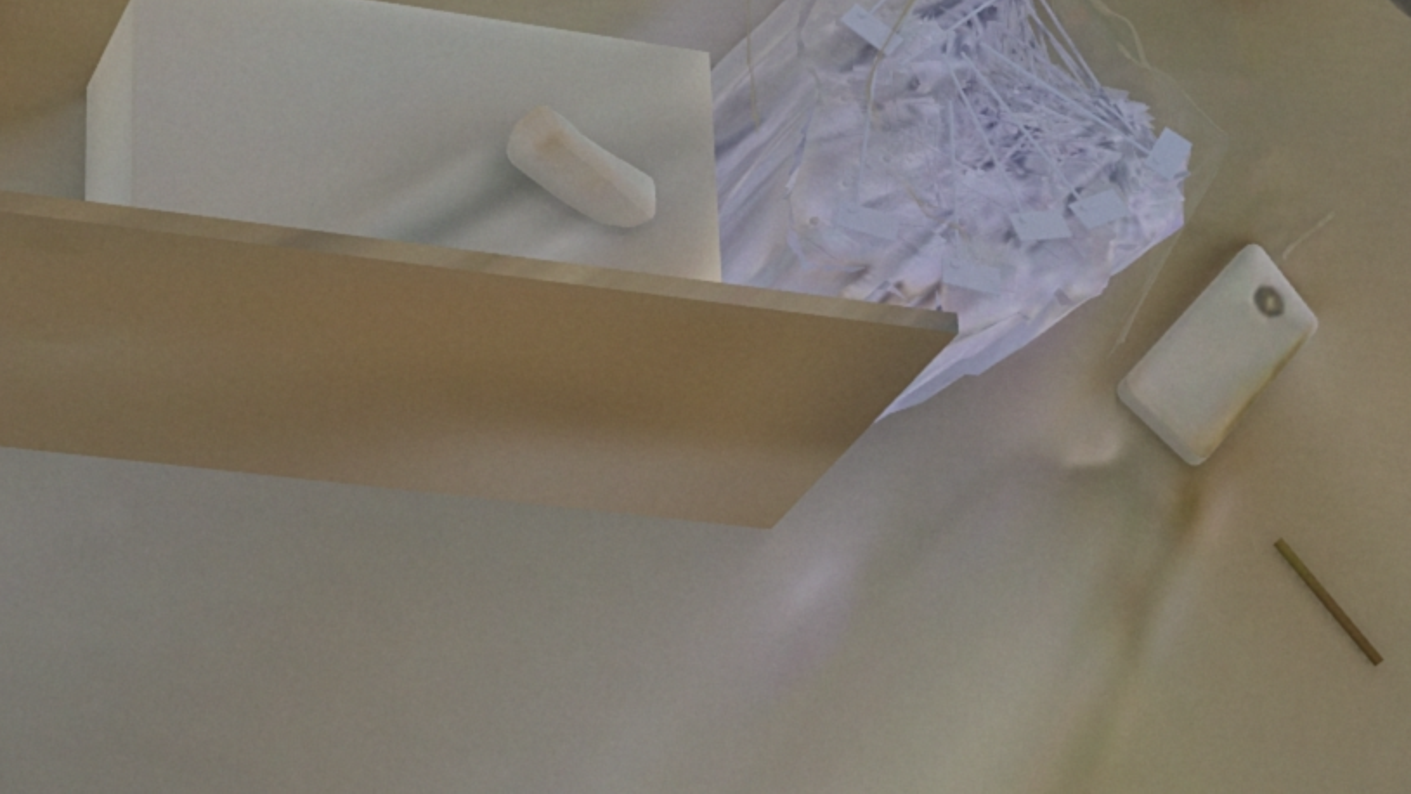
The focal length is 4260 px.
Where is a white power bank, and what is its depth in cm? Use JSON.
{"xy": [1189, 403], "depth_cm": 265.5}
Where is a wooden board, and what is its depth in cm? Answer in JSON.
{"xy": [356, 326], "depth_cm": 227.9}
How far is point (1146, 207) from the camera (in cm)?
262.7
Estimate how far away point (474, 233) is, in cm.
239.4
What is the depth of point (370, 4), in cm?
244.2
